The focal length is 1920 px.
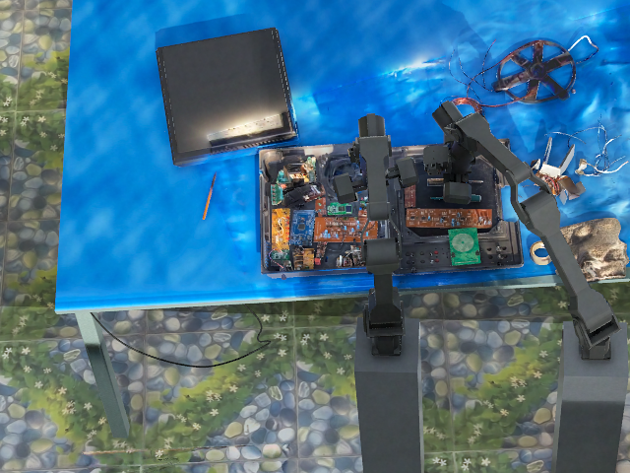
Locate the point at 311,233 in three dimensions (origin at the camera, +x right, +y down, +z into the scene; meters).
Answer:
(-0.008, -0.008, 4.447)

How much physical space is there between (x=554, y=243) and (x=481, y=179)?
42.6cm

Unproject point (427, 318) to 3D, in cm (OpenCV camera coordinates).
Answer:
(30.0, 21.9, 512.6)

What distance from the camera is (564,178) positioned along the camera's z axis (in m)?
4.474

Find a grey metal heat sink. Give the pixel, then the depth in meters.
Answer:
(569,155), 4.497 meters

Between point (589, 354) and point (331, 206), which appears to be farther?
point (331, 206)

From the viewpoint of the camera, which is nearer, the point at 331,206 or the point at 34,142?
the point at 331,206

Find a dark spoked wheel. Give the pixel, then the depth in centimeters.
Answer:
[534,74], 467.5 centimeters

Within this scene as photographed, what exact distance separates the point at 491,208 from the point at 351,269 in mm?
369

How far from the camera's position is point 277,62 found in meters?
4.691

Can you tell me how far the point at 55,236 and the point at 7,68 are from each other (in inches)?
25.43

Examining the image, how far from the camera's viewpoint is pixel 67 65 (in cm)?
569.7

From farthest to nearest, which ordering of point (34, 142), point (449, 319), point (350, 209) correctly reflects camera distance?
point (34, 142)
point (449, 319)
point (350, 209)

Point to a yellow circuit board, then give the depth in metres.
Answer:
(277,232), 4.457 metres

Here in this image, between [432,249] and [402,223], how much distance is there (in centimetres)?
10.0

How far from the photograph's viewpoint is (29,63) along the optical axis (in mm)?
5707

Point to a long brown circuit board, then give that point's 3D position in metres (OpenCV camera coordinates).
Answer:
(453,215), at (0.320, -0.049, 4.454)

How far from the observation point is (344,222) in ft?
14.628

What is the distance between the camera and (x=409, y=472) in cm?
462.7

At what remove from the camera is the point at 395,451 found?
14.910 feet

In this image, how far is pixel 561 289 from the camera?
5165 mm

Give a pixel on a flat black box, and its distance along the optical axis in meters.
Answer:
[255,106], 4.619 meters

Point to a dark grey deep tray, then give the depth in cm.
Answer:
(328, 155), 456.5 cm
